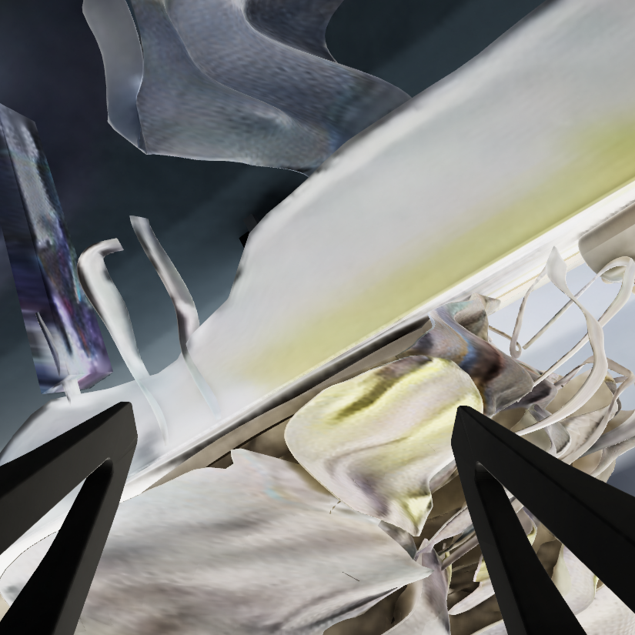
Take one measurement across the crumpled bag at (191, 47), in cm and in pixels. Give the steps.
Real span ≈ 26.2 cm
Opposite edges: (93, 34), (363, 71)
Span in pixels = √((363 - 93)² + (71 - 34)²) = 273 px
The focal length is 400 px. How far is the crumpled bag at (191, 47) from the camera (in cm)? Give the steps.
Depth = focal length × real span / span in pixels = 400 × 26.2 / 273 = 38.4 cm
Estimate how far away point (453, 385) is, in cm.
29.7
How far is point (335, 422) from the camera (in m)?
0.32
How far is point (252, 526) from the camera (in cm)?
32.7
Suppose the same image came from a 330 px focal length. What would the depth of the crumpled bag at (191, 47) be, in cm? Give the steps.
Depth = focal length × real span / span in pixels = 330 × 26.2 / 273 = 31.7 cm
